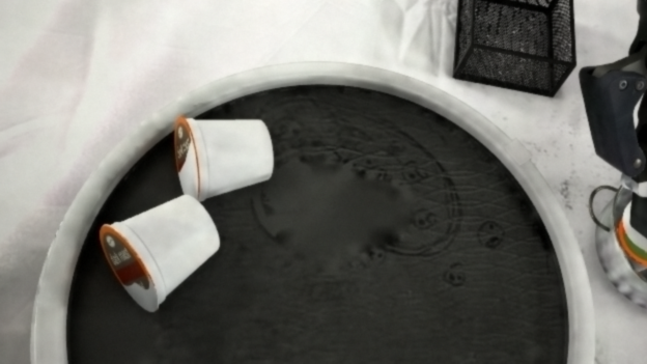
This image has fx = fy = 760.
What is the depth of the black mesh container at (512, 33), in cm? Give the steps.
True size ≈ 11.8 cm
Opposite edges: (456, 27), (575, 41)
Size in the image = √((575 - 456)² + (41 - 27)²) = 120 px
Distance = focal length · true size / size in the image = 760 · 11.8 / 120 = 74.7 cm
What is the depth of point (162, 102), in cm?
65.3
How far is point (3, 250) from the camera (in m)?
0.566
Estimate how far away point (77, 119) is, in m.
0.630
